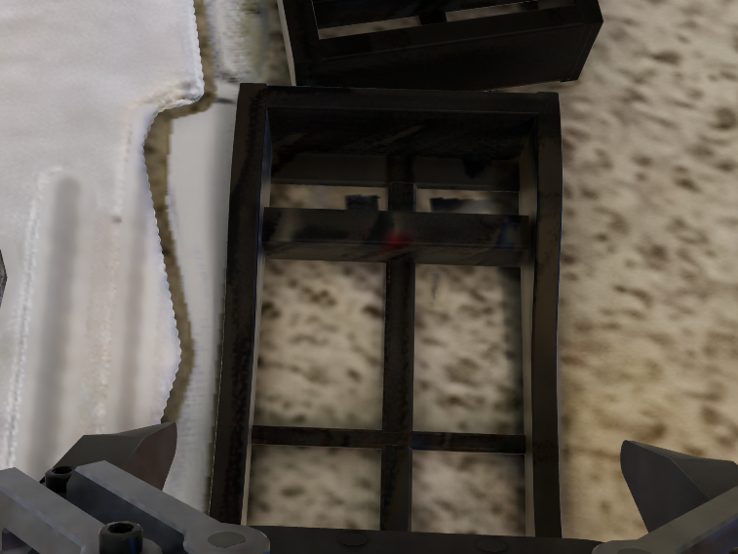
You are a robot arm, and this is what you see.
Let me know whether the surface at (321, 304) is farther from the camera than 5 inches. (yes/no)
Answer:
Yes.
I'd like to know the distance between the surface at (619, 158) and the black tray @ (293, 146).
Answer:
Approximately 3.7 inches.
Give me the range from the camera to the black tray @ (293, 146).
Answer:
Approximately 11.0 inches.
How far from the surface at (541, 166) is the surface at (665, 338)?
Answer:
Approximately 2.4 inches.
